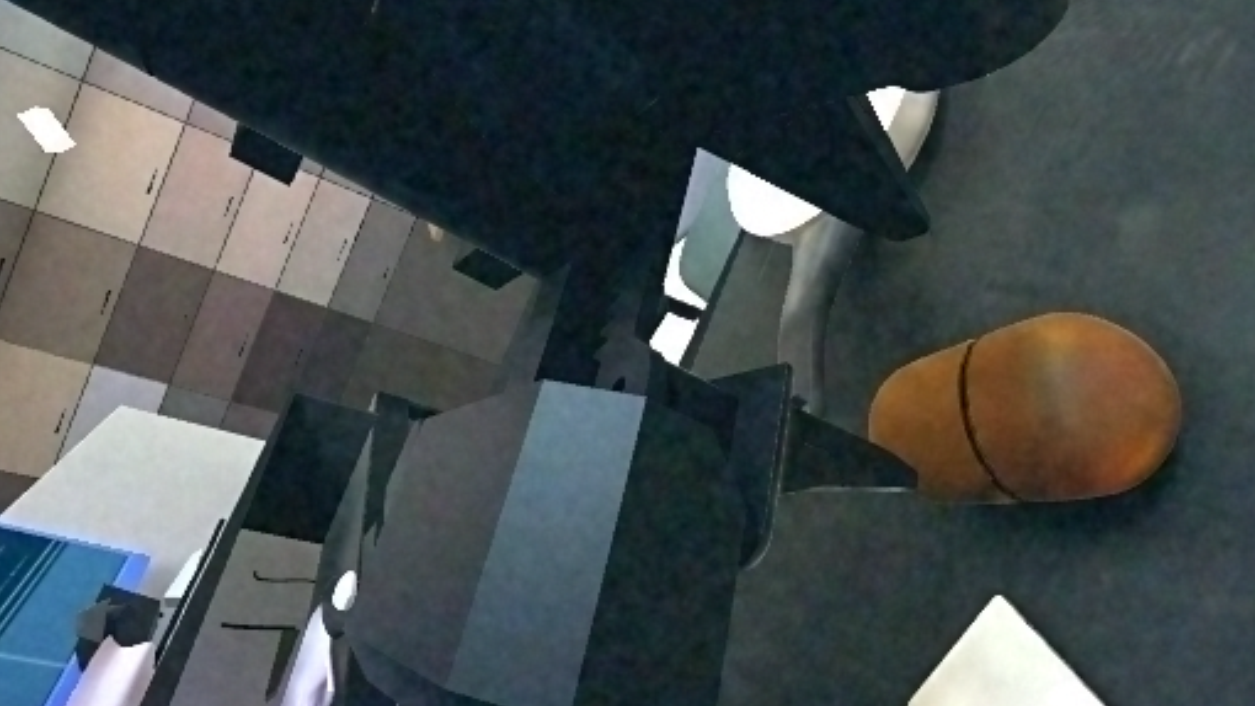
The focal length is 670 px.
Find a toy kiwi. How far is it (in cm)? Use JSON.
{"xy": [1096, 421], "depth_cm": 14.0}
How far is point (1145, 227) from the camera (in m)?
0.18
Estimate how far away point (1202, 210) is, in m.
0.17
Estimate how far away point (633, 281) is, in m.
0.10
